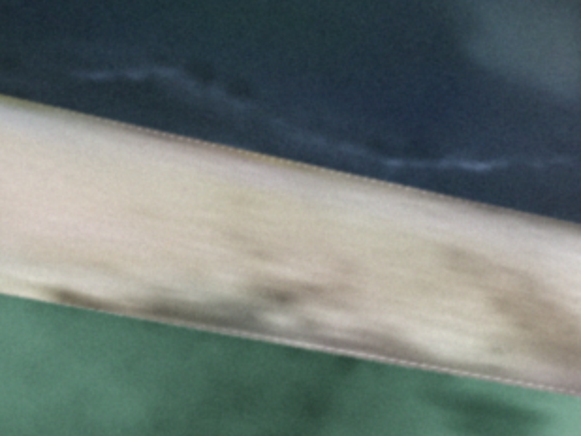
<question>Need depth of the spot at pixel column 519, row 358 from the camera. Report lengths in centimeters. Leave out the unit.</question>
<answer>36.2</answer>
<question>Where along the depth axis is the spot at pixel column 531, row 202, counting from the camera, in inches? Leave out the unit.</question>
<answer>14.5</answer>
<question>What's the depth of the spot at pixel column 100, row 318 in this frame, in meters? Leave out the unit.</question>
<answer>0.321</answer>
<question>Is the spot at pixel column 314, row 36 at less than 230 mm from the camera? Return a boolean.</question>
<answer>false</answer>
